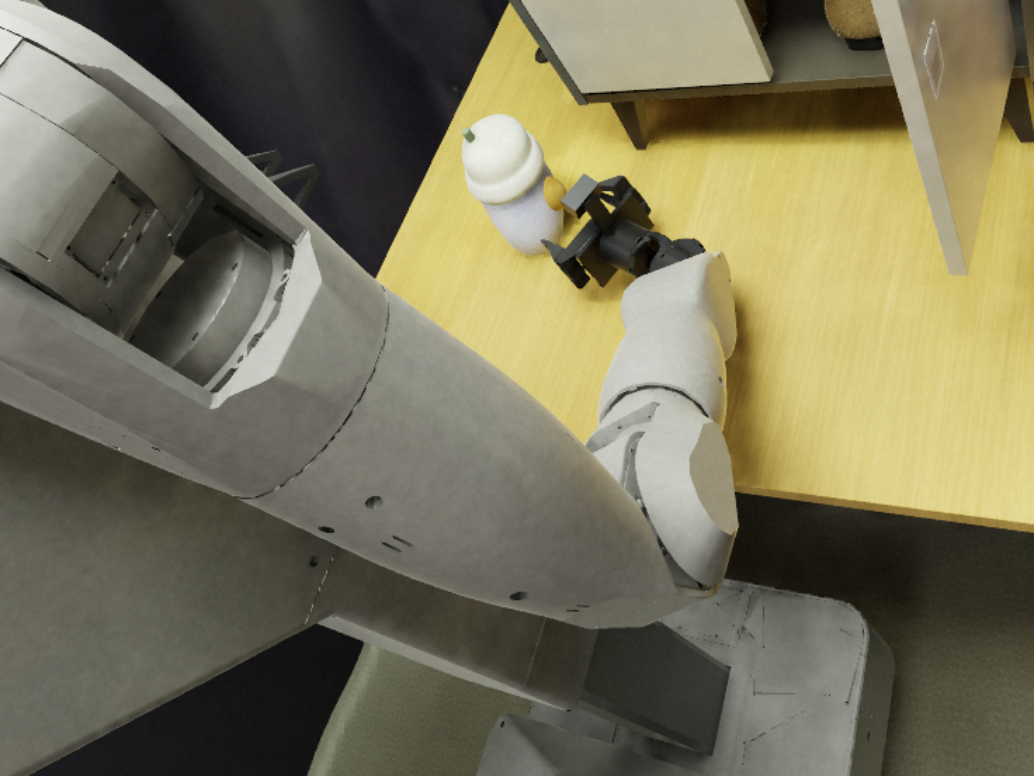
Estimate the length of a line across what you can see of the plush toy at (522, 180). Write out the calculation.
Physical size: about 9.8 cm
Edges: (482, 204), (546, 166)
Size in the image = sqrt((546 - 482)^2 + (204 - 166)^2) = 74 px
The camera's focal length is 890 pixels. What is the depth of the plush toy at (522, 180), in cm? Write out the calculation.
Depth = focal length * physical size / size in the image = 890 * 9.8 / 74 = 117.9 cm
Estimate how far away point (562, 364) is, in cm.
111.1
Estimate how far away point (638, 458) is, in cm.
57.4
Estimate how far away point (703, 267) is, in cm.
87.2
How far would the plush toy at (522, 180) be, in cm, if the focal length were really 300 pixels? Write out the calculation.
Depth = focal length * physical size / size in the image = 300 * 9.8 / 74 = 39.7 cm
